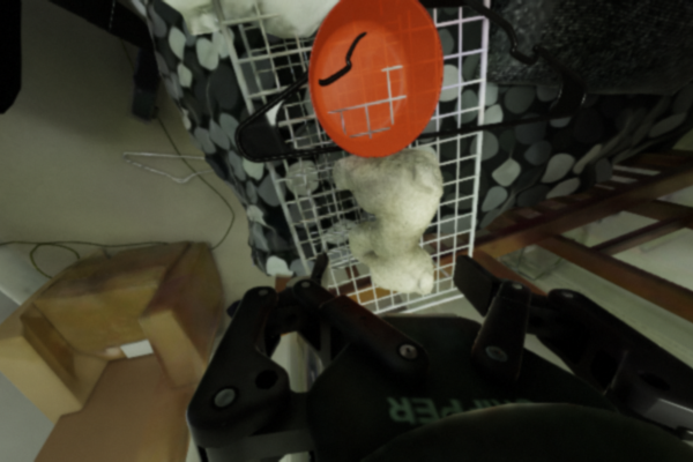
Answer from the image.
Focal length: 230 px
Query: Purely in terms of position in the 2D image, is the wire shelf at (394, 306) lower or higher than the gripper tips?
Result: lower
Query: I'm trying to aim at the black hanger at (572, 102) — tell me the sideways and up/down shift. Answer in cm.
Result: 25.1 cm right, 13.4 cm up
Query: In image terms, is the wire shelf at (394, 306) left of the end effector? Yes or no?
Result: no
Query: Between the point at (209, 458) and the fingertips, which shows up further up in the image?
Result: the fingertips
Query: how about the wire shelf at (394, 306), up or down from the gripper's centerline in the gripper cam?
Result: down
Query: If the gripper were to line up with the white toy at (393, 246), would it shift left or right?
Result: right
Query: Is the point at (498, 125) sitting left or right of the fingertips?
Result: right
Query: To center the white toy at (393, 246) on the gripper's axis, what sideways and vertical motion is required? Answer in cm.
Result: 1.7 cm right, 1.6 cm down
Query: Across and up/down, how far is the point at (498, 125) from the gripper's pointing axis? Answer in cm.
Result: 15.0 cm right, 10.5 cm up
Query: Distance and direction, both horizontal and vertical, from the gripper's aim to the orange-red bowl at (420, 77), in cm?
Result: 4.2 cm right, 14.2 cm up
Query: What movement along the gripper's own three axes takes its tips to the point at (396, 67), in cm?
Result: 2.0 cm right, 15.4 cm up, 11.4 cm forward
